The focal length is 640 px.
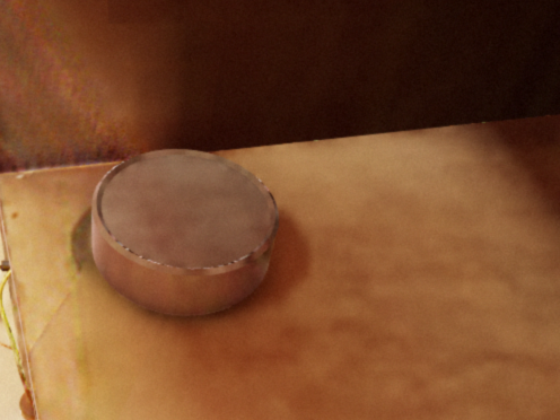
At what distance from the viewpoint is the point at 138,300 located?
0.264 meters

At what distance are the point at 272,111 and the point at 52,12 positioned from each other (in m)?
0.129

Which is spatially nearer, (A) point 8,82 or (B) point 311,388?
(B) point 311,388

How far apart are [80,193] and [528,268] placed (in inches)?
9.05

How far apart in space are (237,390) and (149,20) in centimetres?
16.7

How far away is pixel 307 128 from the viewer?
374 millimetres

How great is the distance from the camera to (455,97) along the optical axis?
408 mm

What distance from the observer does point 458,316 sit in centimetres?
30.0

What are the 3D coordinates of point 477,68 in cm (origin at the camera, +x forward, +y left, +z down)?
(39.8, -11.9, -8.6)

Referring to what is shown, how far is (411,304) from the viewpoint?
300mm

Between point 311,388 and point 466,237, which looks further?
point 466,237

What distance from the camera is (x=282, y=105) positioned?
1.165ft

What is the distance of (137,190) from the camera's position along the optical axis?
282 millimetres

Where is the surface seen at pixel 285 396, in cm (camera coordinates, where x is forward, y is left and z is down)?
(24.9, -0.2, 7.3)

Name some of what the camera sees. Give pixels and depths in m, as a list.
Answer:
- round tin (206,203): 0.284 m

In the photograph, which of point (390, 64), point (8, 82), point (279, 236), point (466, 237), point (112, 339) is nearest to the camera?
point (112, 339)

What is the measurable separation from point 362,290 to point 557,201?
15.6 centimetres

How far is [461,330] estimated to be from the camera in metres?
0.294
